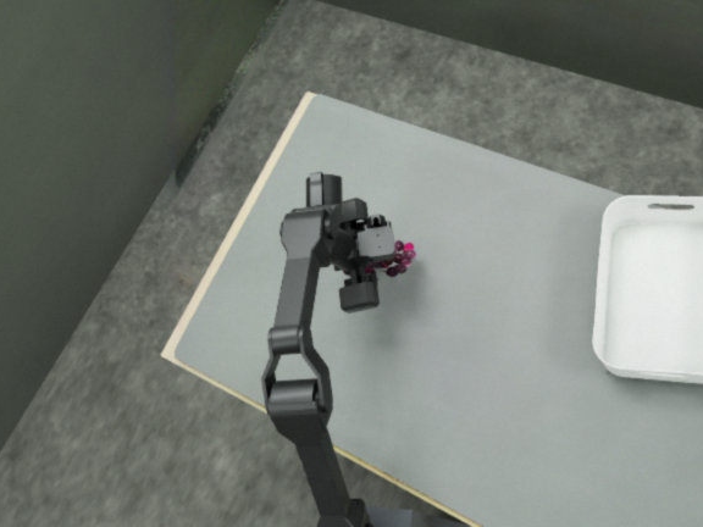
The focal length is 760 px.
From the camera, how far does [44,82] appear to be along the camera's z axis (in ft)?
6.83

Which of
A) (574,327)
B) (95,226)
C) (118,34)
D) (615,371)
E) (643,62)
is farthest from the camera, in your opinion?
(95,226)

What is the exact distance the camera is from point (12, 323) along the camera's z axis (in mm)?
2292

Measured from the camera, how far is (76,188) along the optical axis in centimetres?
230.4

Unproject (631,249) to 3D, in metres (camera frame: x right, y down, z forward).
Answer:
(0.474, -0.024, 1.267)

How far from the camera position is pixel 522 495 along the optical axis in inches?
46.65

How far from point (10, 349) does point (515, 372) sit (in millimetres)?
1667

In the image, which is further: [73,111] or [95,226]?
[95,226]

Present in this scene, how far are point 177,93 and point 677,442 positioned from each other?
1.92 m

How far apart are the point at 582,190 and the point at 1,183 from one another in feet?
5.05

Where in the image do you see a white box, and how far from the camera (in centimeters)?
[673,276], 123.0 centimeters

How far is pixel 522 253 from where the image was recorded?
1327mm

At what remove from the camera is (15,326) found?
2303 millimetres

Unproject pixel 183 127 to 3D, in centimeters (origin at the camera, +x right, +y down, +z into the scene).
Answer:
(-56.1, -45.6, 259.4)

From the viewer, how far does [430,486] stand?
123.5cm

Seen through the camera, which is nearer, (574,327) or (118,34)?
(574,327)

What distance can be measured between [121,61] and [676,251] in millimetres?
1690

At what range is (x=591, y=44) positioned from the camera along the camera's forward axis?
212.1 cm
